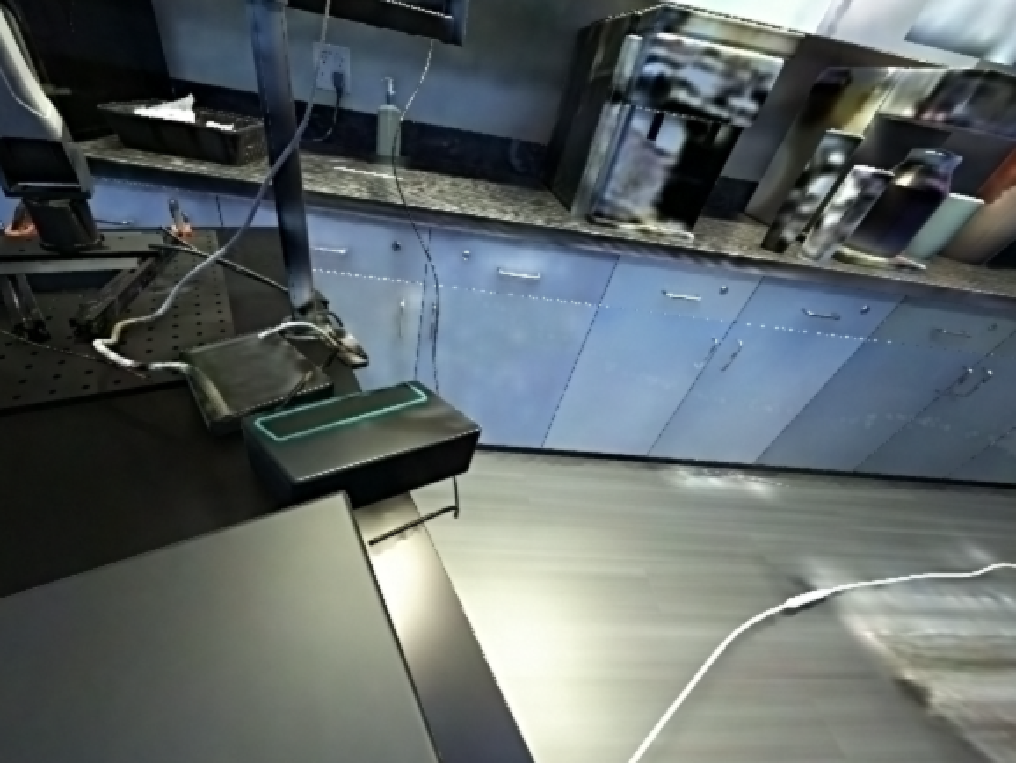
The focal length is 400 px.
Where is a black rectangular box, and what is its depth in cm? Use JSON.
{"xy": [378, 431], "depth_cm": 34.2}
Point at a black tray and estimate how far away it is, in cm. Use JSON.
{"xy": [173, 134], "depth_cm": 89.6}
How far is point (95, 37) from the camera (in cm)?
90.7
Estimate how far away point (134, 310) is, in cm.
51.5
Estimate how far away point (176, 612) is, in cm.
19.7
